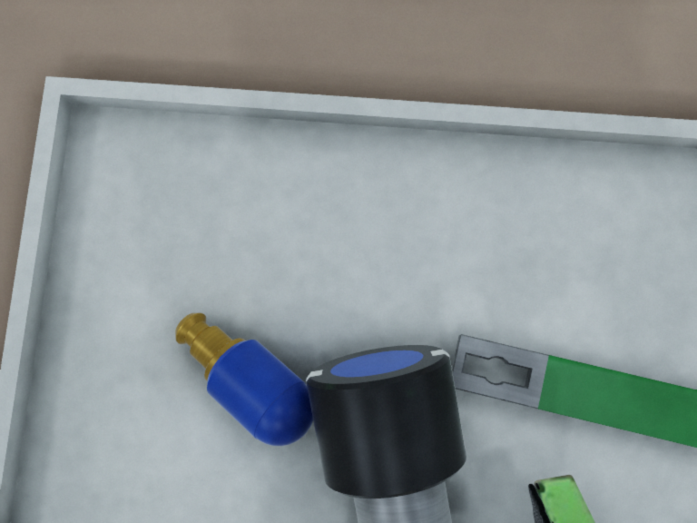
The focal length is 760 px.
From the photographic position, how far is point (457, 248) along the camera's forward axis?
0.20 metres

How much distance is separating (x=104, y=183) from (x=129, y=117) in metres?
0.02

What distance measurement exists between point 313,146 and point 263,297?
44mm

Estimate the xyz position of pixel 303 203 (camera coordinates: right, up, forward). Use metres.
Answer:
(-0.012, 0.016, 0.208)

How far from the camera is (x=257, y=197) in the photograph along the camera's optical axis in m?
0.21

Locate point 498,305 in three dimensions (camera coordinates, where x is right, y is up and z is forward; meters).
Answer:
(0.040, -0.012, 0.200)

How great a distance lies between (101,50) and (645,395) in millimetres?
178

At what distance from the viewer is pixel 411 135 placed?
209mm

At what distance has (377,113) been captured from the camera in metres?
0.20

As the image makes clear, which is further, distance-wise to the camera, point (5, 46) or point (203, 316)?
point (5, 46)

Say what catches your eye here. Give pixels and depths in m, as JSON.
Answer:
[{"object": "lens", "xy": [393, 435], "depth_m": 0.162}, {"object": "flashbulb", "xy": [247, 393], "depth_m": 0.181}, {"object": "long green strip", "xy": [635, 401], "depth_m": 0.191}]

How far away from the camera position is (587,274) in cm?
20.0

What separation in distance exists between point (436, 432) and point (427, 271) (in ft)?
0.17

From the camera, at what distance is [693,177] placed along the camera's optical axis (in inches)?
7.97

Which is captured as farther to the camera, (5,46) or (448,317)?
(5,46)

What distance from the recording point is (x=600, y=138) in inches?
7.98

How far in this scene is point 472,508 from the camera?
19.3 cm
